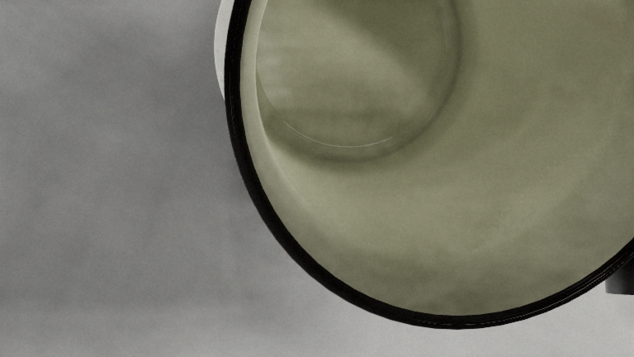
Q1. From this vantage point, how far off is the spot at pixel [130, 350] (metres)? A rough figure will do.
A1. 0.22

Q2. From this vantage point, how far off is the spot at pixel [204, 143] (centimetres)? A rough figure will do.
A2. 23

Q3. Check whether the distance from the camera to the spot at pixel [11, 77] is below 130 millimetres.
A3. nope

